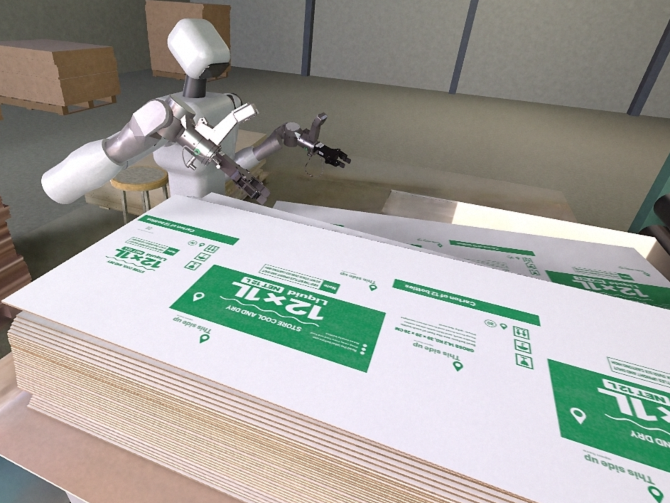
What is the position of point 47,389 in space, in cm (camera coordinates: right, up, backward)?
(-55.6, -26.7, -74.7)

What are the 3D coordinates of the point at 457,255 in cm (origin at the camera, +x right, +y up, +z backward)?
(42.0, -1.2, -149.4)

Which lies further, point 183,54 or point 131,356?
point 183,54

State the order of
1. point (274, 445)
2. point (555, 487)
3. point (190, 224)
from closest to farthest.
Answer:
point (555, 487)
point (274, 445)
point (190, 224)

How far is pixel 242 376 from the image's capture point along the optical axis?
0.660 meters

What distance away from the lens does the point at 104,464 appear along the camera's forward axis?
28.35 inches

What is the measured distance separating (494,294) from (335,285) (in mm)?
346

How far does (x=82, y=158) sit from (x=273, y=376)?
652 millimetres

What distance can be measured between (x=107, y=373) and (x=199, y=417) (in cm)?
19.0

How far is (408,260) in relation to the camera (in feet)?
3.358

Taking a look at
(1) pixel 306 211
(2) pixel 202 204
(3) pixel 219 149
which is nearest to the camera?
(3) pixel 219 149

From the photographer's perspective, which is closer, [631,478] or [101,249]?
[631,478]

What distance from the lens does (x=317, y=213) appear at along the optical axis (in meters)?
1.669

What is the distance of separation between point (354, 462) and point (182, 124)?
2.373 ft

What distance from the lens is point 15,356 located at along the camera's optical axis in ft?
2.474

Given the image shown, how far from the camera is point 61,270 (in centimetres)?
83.3

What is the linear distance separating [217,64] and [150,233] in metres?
0.566

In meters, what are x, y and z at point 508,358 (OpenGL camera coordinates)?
(0.305, -0.191, -0.772)

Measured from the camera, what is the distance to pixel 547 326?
86.6cm

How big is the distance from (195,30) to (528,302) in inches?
44.26

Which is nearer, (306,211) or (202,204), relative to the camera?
(202,204)

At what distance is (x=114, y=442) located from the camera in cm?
75.1

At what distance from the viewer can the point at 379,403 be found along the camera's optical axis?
2.139 ft
